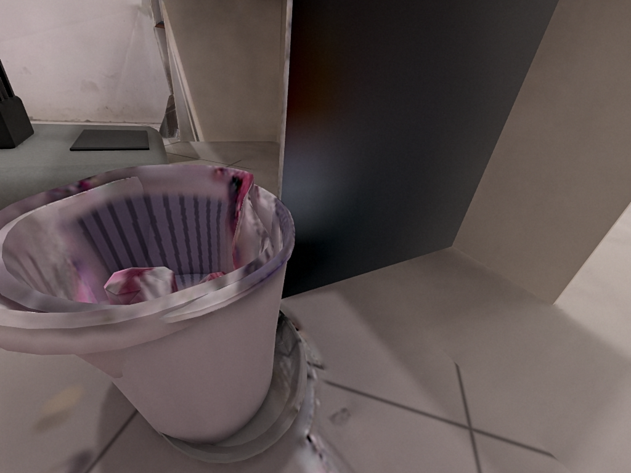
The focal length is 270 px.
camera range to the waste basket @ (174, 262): 38.3 cm
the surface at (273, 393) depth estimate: 37.7 cm
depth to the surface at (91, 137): 67.1 cm
